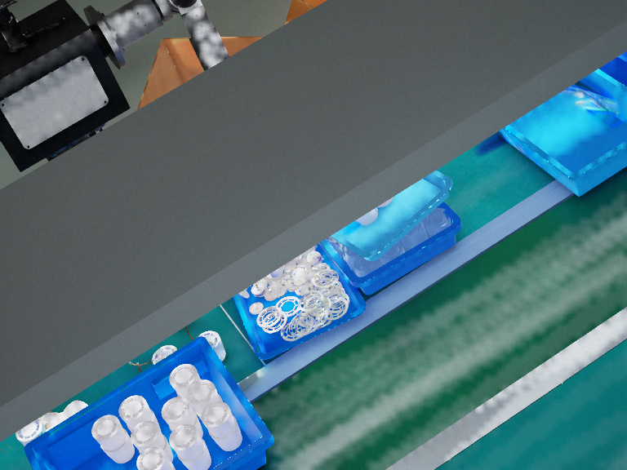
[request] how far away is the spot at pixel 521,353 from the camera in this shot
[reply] 2.3 m
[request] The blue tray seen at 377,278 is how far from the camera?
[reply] 2.4 m
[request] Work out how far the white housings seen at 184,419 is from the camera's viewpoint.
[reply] 2.3 m
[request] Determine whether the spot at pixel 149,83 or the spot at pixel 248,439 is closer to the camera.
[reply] The spot at pixel 248,439
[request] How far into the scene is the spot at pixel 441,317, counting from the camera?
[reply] 2.4 m
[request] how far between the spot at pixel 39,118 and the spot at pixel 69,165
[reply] 1.3 m
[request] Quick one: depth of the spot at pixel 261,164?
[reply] 1.2 m
